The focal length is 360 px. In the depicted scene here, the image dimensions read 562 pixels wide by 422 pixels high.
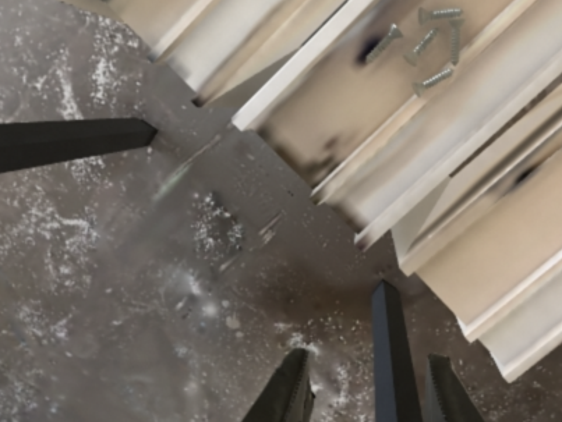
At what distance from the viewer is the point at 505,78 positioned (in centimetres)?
13.6

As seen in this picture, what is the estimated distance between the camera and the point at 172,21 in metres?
0.17

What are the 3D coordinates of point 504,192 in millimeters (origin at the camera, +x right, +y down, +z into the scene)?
(104, -9, 149)

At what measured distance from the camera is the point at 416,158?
15.6cm

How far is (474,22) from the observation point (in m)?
0.13

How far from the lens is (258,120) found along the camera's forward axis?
16.8 centimetres

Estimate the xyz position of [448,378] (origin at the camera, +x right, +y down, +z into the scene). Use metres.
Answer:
(0.037, 0.036, 0.078)

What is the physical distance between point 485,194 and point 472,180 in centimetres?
2.4

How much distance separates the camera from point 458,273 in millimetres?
169

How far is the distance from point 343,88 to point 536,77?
86 millimetres

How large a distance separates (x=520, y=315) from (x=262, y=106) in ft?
0.53

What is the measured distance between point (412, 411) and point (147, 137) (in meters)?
0.69

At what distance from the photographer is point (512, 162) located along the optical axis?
150 mm

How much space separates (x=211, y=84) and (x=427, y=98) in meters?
0.10

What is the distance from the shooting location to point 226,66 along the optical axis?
16.2cm

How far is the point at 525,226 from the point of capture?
0.15 metres

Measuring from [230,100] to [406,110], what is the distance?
3.66 inches

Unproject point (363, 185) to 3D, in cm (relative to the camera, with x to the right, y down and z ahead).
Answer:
(4.0, -1.3, 16.5)
